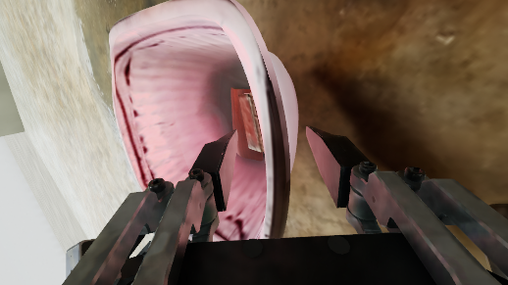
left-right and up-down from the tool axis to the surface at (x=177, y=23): 7 cm left, then 7 cm up
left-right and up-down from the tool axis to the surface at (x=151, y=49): 12 cm left, then 5 cm up
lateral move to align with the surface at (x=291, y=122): 2 cm right
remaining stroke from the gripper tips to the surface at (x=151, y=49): 9 cm
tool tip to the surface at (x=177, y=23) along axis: 3 cm
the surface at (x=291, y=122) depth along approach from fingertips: 3 cm
